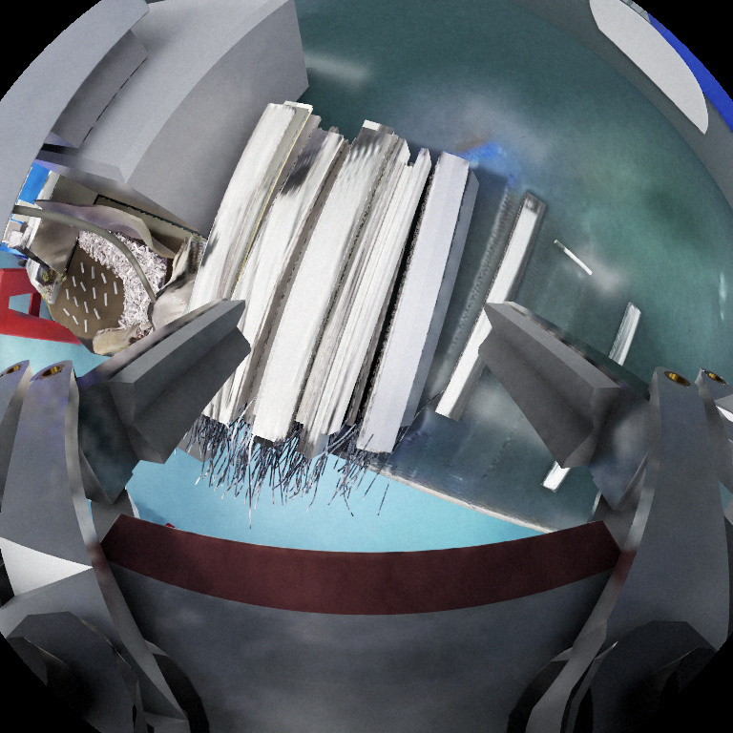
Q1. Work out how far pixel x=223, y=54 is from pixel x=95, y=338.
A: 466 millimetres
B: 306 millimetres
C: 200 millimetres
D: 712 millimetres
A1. B

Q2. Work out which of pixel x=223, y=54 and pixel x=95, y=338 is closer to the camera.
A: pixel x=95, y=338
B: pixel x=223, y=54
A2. B

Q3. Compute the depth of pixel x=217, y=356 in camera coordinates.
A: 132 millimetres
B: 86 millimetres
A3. B

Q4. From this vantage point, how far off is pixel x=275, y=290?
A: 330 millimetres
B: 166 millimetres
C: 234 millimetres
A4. C

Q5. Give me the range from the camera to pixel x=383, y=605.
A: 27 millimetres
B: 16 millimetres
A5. B

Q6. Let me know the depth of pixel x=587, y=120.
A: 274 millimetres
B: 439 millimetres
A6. A

